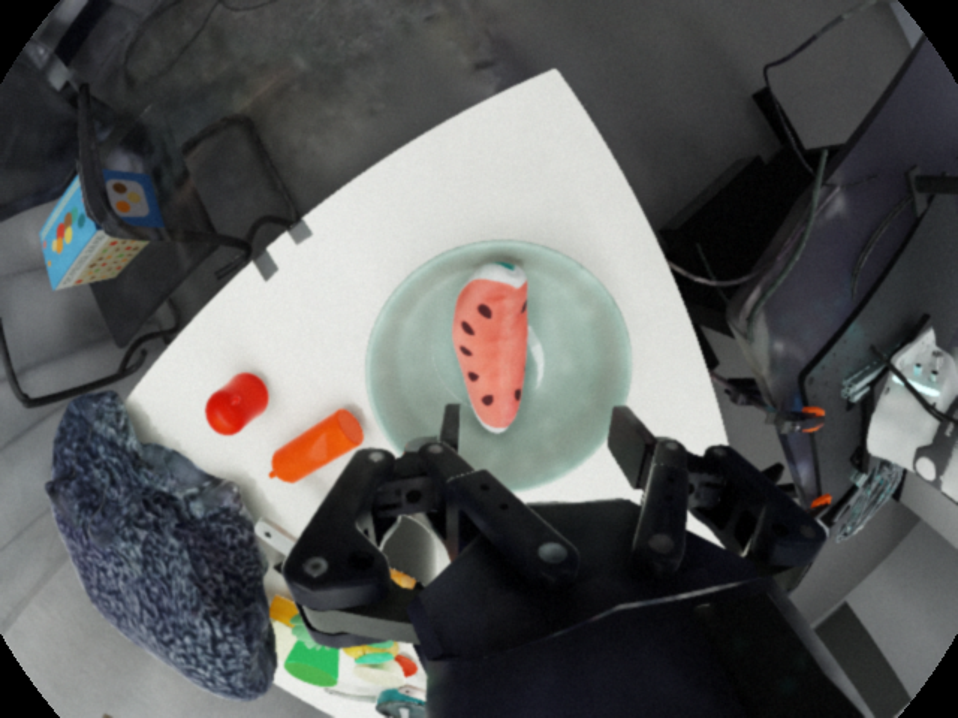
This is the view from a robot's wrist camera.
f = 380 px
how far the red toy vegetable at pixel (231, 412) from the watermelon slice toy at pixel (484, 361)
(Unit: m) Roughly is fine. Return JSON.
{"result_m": 0.21}
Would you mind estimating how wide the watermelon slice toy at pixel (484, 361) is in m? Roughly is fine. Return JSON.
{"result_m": 0.05}
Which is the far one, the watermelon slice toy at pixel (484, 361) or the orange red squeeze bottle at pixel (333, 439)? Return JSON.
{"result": "orange red squeeze bottle"}
